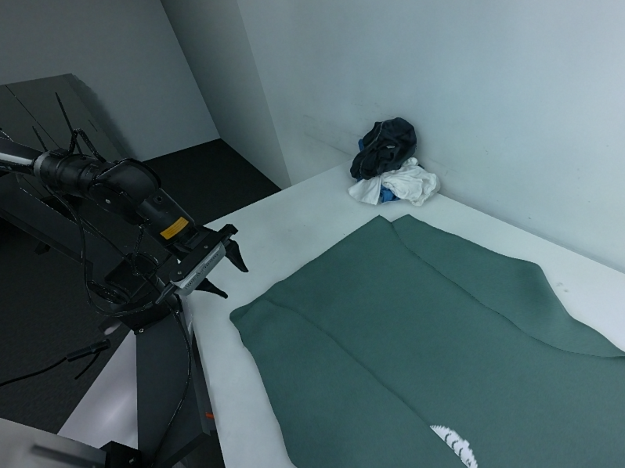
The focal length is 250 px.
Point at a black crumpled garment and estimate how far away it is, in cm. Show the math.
Location: (389, 138)
Endpoints: (363, 178), (407, 122)
Apparent span = sqrt((407 - 363)^2 + (178 - 122)^2) = 71 px
Real span ≈ 23.3 cm
Depth = focal length * real span / apparent span = 250 * 23.3 / 71 = 82.0 cm
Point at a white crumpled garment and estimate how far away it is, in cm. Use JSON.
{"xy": [422, 182], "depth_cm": 79.6}
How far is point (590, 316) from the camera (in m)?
0.469
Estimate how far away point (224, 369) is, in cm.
48.0
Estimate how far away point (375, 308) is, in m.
0.536
